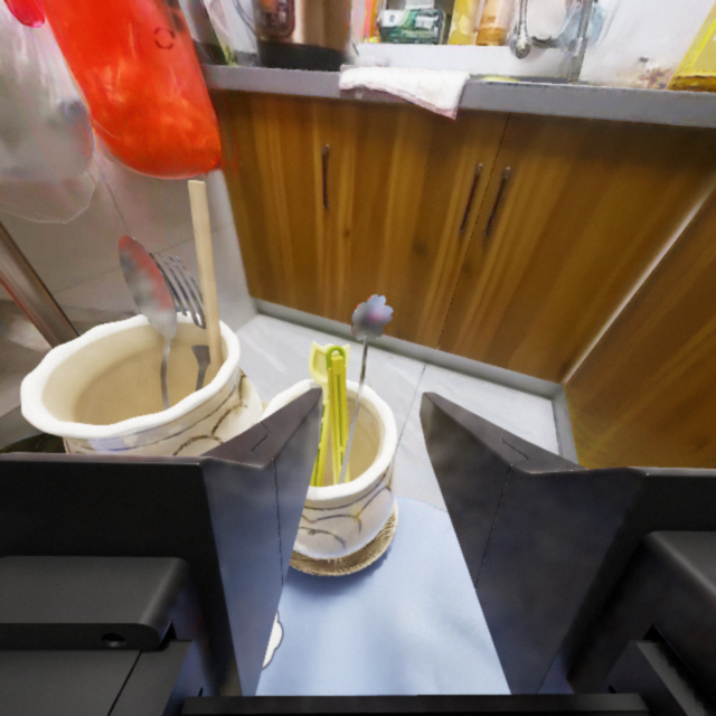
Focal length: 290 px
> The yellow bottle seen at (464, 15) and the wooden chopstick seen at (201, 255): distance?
The straight-line distance between the yellow bottle seen at (464, 15) and the wooden chopstick seen at (201, 255) is 1434 millimeters.
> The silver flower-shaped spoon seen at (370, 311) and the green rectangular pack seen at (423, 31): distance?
The straight-line distance between the silver flower-shaped spoon seen at (370, 311) and the green rectangular pack seen at (423, 31) is 1447 millimeters.
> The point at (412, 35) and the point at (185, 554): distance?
The straight-line distance between the point at (412, 35) and the point at (185, 554) is 1581 millimeters.
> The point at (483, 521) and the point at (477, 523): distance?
The straight-line distance between the point at (483, 521) and the point at (477, 523) is 3 millimeters.
